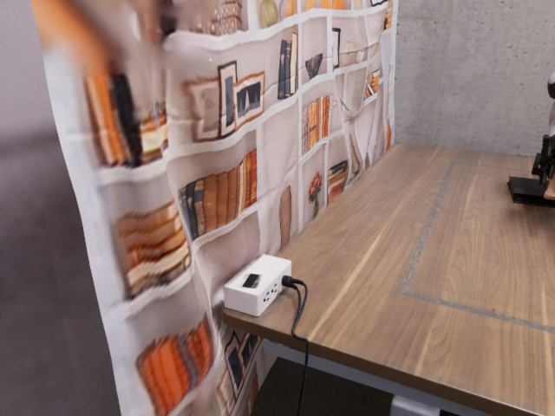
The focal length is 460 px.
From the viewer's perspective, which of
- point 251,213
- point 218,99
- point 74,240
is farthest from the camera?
point 74,240

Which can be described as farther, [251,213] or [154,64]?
[251,213]

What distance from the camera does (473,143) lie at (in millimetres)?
1921

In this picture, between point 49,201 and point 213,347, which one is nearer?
point 213,347

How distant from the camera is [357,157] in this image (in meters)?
1.490

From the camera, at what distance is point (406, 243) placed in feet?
3.554

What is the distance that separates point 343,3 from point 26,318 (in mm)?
1168

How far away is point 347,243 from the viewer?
42.43 inches

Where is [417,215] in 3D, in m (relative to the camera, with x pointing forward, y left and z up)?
(1.246, -0.377, -0.020)

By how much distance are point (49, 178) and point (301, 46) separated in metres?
0.760

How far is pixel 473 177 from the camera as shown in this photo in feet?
5.178

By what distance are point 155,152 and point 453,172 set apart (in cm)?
133.6

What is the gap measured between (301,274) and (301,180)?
9.42 inches

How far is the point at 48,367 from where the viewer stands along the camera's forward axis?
1341 mm

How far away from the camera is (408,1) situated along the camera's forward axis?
1.865 meters

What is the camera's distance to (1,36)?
105.3 centimetres

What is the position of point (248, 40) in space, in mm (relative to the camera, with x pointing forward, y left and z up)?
(735, 46, 267)
